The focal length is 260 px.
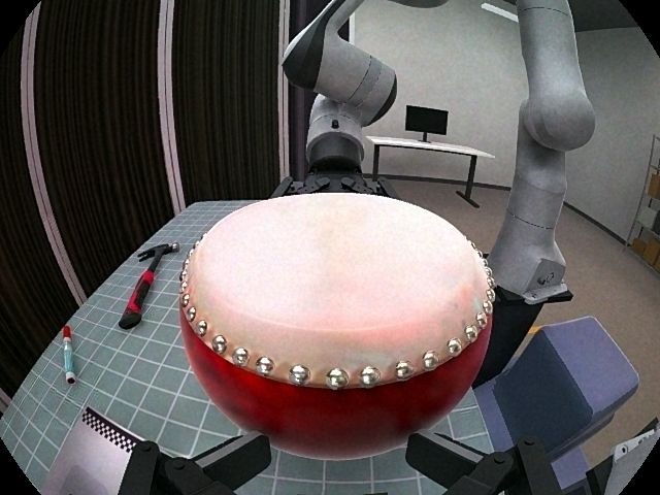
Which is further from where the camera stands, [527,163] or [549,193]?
[527,163]

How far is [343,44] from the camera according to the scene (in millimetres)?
290

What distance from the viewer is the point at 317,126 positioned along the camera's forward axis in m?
0.36

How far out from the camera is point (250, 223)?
18.1 cm

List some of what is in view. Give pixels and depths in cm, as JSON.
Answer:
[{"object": "red drum", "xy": [328, 323], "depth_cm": 9.8}]

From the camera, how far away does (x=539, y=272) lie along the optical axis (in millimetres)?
383

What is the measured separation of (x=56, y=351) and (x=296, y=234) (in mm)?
496

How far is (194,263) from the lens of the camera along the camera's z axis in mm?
141

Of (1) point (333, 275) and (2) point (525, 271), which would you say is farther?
(2) point (525, 271)

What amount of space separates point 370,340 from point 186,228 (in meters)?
0.73

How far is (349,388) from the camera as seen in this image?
88 millimetres

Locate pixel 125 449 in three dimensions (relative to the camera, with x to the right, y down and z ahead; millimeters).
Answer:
(-193, 190, 139)

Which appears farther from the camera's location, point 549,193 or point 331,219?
point 549,193

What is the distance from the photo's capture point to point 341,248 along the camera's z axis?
0.498ft

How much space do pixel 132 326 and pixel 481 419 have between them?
518 mm

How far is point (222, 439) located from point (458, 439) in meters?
0.26

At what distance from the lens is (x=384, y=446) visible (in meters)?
0.10

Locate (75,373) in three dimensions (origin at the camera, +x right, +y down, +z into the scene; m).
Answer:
(-0.385, 0.191, 0.228)
